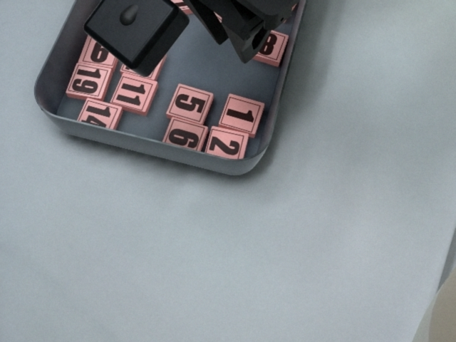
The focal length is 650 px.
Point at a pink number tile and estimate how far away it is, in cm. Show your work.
Position in the image: (236, 118)
Edge pixels: (223, 109), (259, 121)
Size in pixels = sqrt((259 - 223)^2 + (121 - 109)^2) = 38 px
Real size: about 3.0 cm
Distance = focal length * real size / size in pixels = 650 * 3.0 / 38 = 51.3 cm
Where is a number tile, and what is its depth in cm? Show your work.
Position in the image: (190, 107)
Edge pixels: (171, 100), (208, 111)
Size in pixels = sqrt((208 - 171)^2 + (111 - 100)^2) = 39 px
Real size: about 3.1 cm
Distance = focal length * real size / size in pixels = 650 * 3.1 / 39 = 51.7 cm
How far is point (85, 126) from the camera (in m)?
0.481
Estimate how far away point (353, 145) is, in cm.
52.5
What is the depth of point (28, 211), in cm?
49.2
